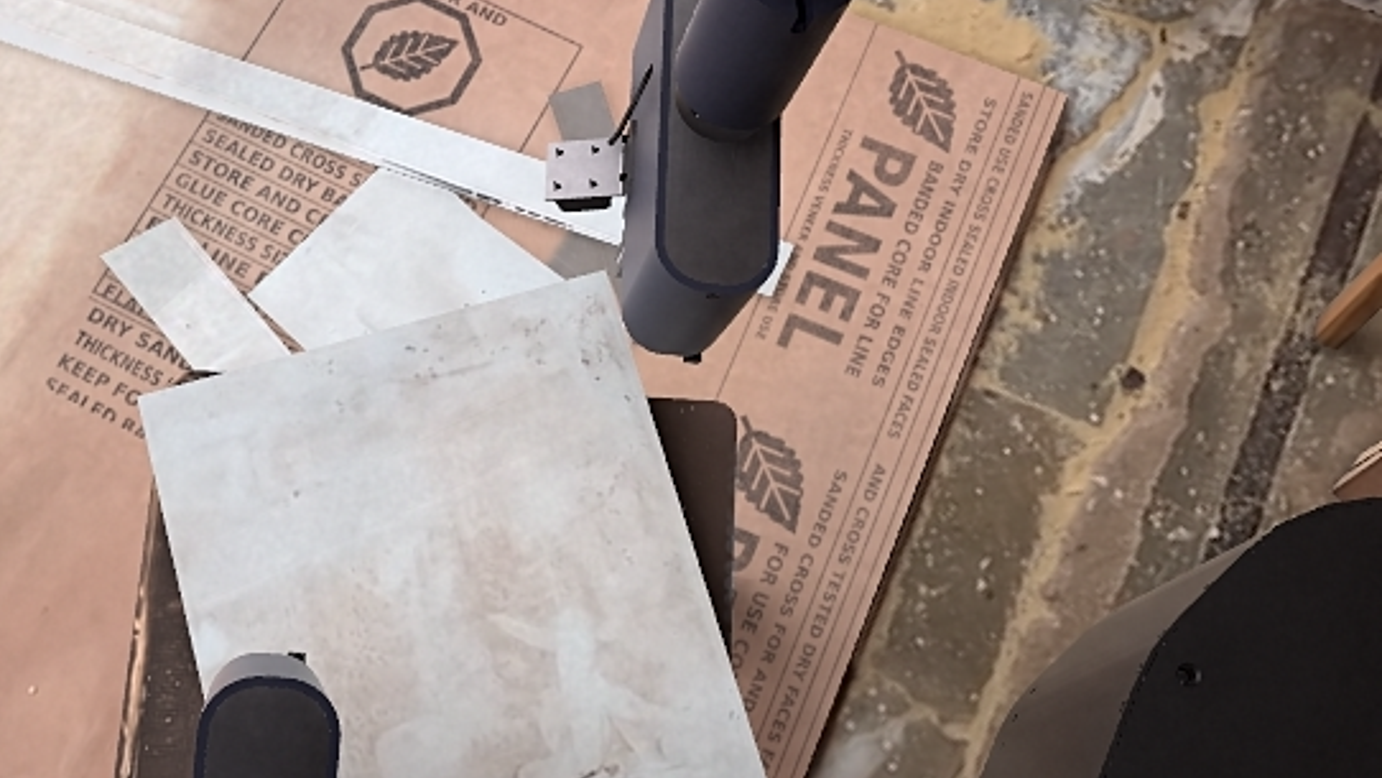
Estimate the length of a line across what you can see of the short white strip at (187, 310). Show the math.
True size ≈ 6.8 cm
Endpoints: (163, 331), (226, 278)
Size in the image = √((226 − 163)² + (331 − 278)²) = 82 px
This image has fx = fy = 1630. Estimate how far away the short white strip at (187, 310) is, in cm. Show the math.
Depth = focal length × true size / size in the image = 1630 × 6.8 / 82 = 135.2 cm
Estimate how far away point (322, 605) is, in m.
0.780
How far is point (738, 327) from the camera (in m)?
1.337
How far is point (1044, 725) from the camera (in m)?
1.003
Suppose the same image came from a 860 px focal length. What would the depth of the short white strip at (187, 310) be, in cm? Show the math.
Depth = focal length × true size / size in the image = 860 × 6.8 / 82 = 71.3 cm
